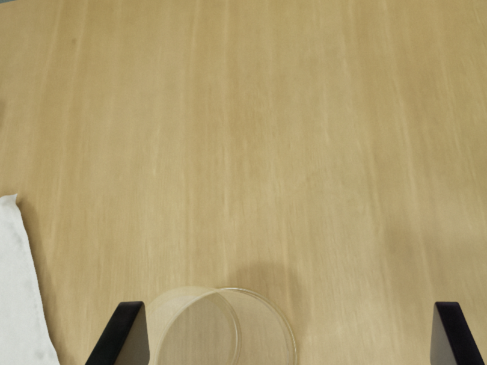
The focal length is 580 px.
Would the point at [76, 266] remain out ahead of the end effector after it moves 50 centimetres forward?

No

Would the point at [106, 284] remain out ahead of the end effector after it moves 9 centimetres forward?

Yes

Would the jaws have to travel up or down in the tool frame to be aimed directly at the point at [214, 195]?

To aim directly at the point at [214, 195], the end effector must shift, in its own frame, down.

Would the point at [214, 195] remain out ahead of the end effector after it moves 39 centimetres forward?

No

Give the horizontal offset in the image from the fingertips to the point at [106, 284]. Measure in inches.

For the point at [106, 284]: 5.1 inches to the left.

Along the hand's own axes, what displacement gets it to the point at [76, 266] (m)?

Using the gripper's own axes, the move from the fingertips to the point at [76, 266] is 0.152 metres to the left, 0.097 metres down and 0.189 metres forward.

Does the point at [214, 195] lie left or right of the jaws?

Left, judging by the image.

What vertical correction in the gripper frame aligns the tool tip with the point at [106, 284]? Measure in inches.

The gripper's vertical error to the point at [106, 284], expressed in its own frame, is 4.1 inches down.

